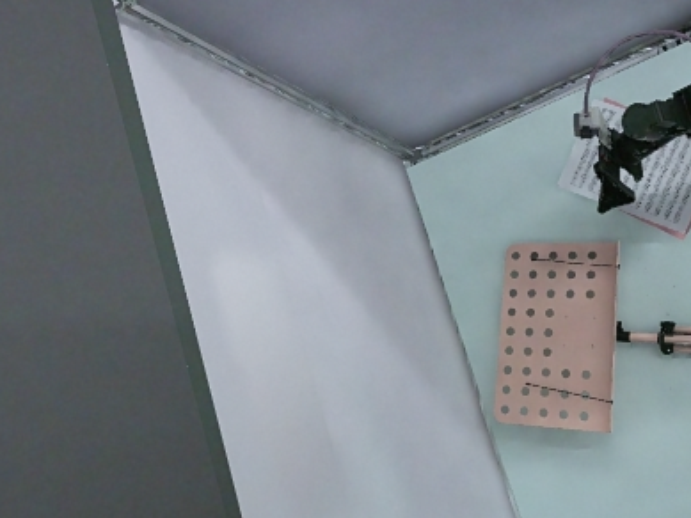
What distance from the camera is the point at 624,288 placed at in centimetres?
156.3

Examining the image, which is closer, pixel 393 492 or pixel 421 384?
pixel 393 492

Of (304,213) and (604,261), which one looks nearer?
(304,213)

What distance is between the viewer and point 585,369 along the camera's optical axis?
151.9 cm

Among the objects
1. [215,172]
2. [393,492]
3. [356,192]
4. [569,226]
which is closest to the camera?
[215,172]

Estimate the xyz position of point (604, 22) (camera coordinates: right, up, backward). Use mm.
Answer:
(524, 480, -1465)

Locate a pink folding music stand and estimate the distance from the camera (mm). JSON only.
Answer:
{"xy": [597, 323], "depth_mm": 1528}

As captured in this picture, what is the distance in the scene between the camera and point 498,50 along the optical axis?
145.4 centimetres

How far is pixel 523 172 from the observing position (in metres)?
1.687

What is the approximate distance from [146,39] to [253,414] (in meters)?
0.531

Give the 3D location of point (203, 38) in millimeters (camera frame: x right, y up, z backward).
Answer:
(-206, 323, -1121)

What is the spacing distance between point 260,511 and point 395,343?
574 millimetres

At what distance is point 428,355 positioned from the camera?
5.104 ft

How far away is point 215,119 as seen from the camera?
1.143 m

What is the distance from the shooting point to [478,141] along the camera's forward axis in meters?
1.743

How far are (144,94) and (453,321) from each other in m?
1.002

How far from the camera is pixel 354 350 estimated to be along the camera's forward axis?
126.3 cm

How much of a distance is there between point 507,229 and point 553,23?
482mm
